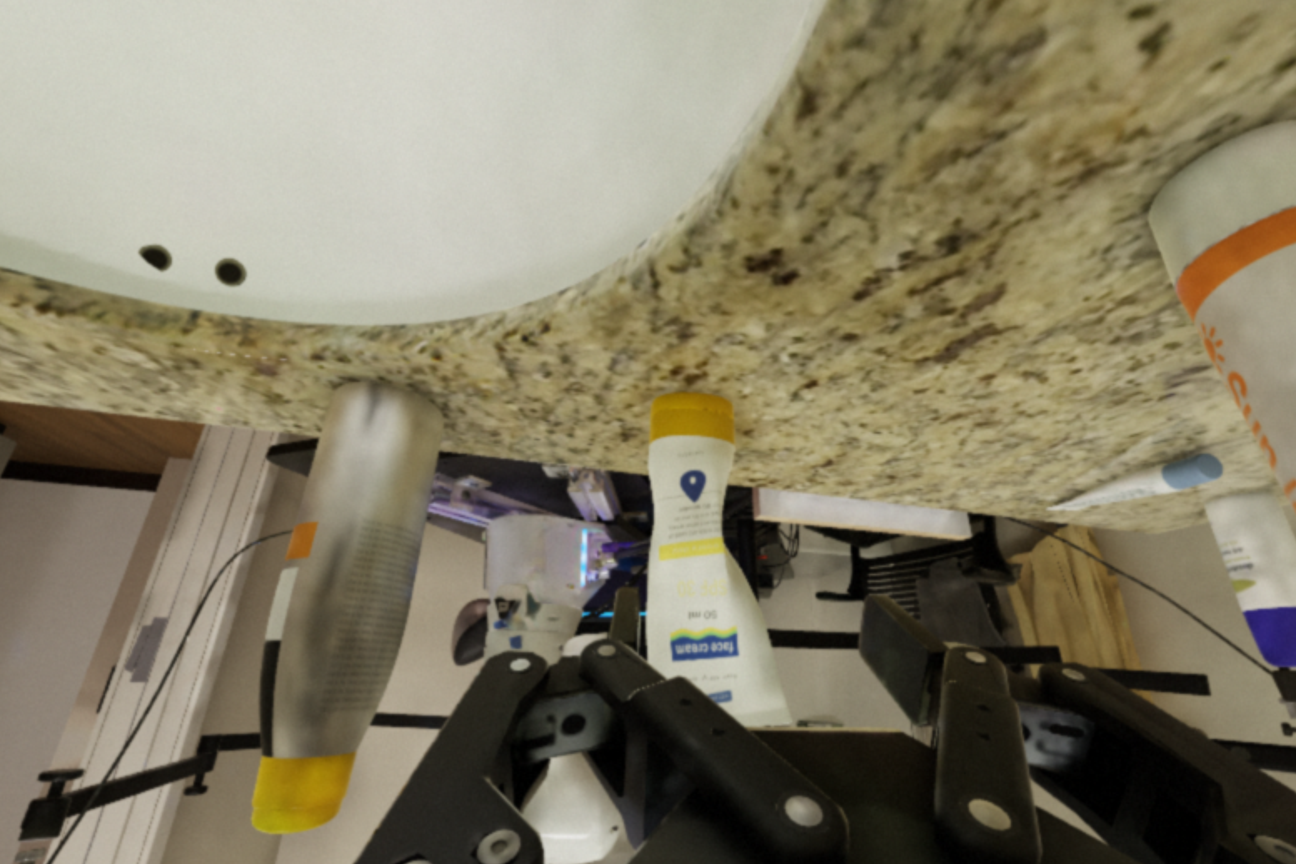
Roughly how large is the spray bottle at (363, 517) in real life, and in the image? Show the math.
Actual span: about 16.5 cm
Opposite edges: (303, 757), (396, 387)
Apparent span = sqrt((396 - 303)^2 + (757 - 387)^2) = 382 px
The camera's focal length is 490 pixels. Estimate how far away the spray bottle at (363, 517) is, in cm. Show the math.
Depth = focal length * actual span / apparent span = 490 * 16.5 / 382 = 21.2 cm
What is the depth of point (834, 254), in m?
0.167
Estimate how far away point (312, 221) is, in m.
0.238
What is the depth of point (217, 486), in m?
1.068
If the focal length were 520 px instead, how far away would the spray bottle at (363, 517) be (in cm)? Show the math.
Depth = focal length * actual span / apparent span = 520 * 16.5 / 382 = 22.5 cm
